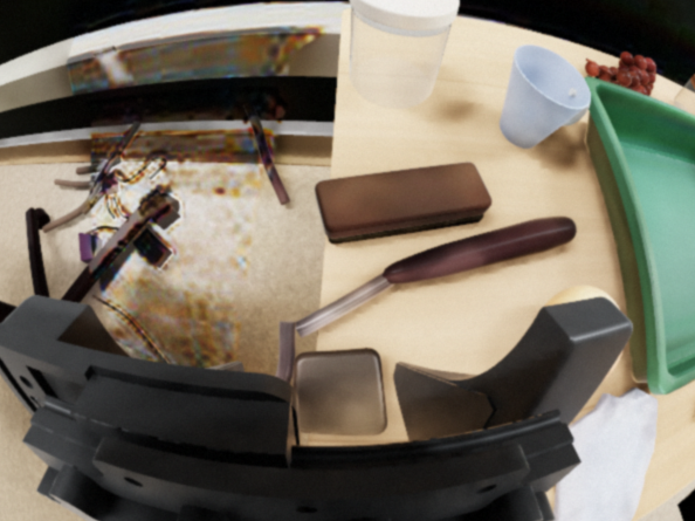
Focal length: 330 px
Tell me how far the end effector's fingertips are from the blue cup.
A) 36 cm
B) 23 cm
B
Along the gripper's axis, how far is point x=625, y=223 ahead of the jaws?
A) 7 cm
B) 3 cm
A
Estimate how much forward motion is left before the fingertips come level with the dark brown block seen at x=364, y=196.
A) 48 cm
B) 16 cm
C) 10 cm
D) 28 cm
C
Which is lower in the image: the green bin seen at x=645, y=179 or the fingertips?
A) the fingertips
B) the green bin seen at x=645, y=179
A
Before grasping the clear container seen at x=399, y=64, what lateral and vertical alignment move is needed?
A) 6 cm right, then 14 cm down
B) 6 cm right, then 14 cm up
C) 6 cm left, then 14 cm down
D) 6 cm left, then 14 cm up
B
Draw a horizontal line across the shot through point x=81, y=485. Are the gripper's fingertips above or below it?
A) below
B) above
B
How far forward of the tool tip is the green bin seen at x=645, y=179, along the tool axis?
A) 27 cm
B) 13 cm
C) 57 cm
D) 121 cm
B
